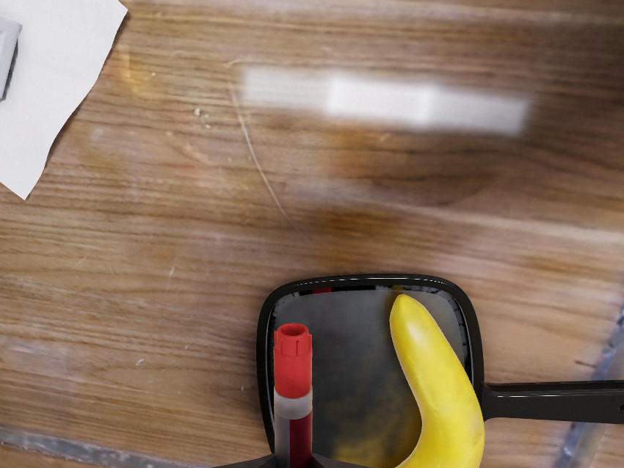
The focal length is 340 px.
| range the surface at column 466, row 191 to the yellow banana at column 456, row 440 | 14.6 cm |
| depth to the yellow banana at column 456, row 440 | 20.0 cm |
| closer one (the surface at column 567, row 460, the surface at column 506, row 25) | The surface at column 506, row 25 |
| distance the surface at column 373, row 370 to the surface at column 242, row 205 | 14.4 cm |
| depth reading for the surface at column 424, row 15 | 18.7 cm |
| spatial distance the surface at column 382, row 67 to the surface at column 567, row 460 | 29.4 cm |
